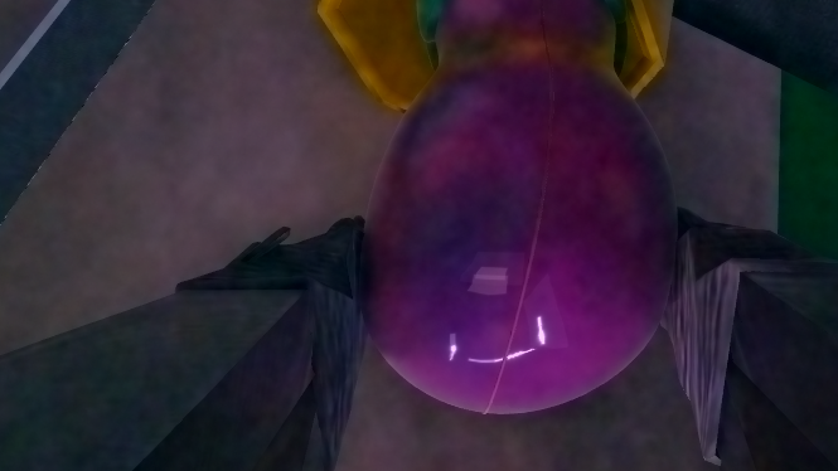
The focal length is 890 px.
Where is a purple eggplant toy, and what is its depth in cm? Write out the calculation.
Position in the image: (523, 35)
Endpoints: (393, 135), (675, 197)
Span in the image = √((675 - 393)² + (197 - 135)²) = 289 px
Actual span ≈ 3.3 cm
Distance from the camera = focal length · actual span / span in the image = 890 · 3.3 / 289 = 10.2 cm
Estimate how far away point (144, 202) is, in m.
0.127
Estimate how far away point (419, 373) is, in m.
0.097
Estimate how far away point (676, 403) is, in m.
0.142
